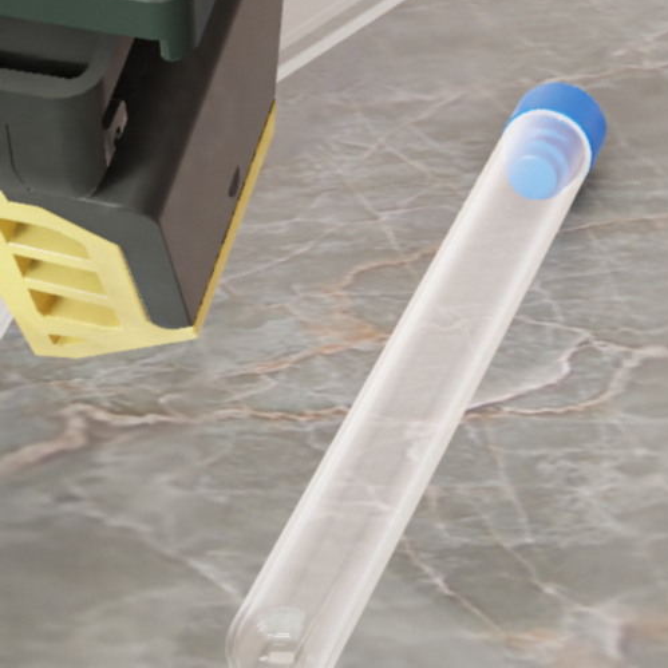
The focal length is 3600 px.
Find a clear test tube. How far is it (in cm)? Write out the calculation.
Position in the image: (530, 181)
Edge pixels: (368, 376), (459, 423)
Apparent size = sqrt((459 - 368)^2 + (423 - 376)^2) = 102 px
Physical size: about 1.4 cm
Distance from the camera = focal length * physical size / apparent size = 3600 * 1.4 / 102 = 49.4 cm
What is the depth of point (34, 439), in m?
0.500
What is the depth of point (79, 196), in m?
0.398
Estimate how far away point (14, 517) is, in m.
0.483
